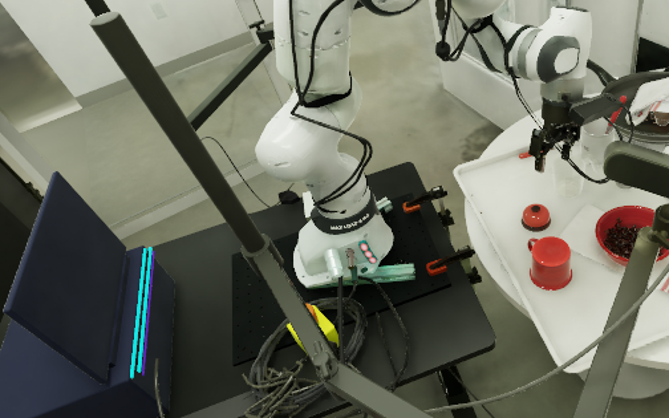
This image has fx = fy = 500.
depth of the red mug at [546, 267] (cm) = 95
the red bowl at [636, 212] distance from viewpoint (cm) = 99
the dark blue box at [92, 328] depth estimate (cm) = 96
